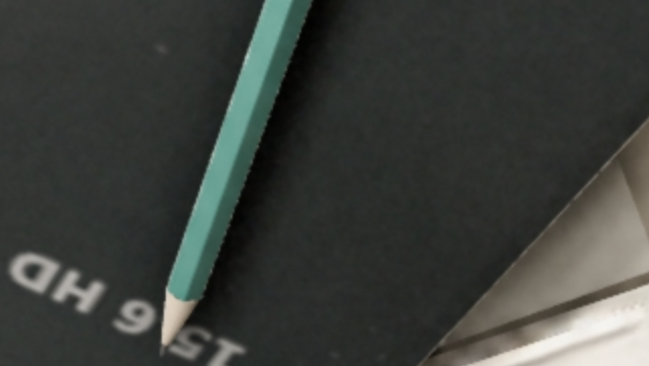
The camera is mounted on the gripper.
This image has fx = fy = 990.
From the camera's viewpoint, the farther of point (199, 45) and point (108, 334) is point (108, 334).
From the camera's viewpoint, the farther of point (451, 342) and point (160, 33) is point (451, 342).
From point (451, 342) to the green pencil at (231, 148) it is 0.088 m.
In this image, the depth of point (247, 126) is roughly 0.168 m.
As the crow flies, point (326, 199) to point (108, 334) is 0.055 m.
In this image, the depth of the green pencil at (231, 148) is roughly 0.170 m.
